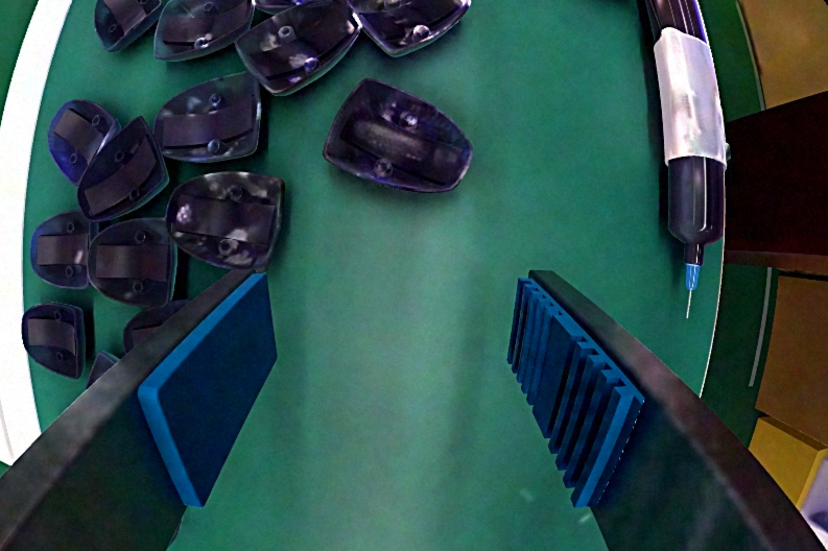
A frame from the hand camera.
Depth to the dark curved shell at x=423, y=151, please.
12.4 cm

Tell me the along-axis distance from the gripper's tips to the glue dispenser rod.
5.6 cm

So is point x=126, y=81 closer to the fingertips, or point x=254, y=75?
point x=254, y=75

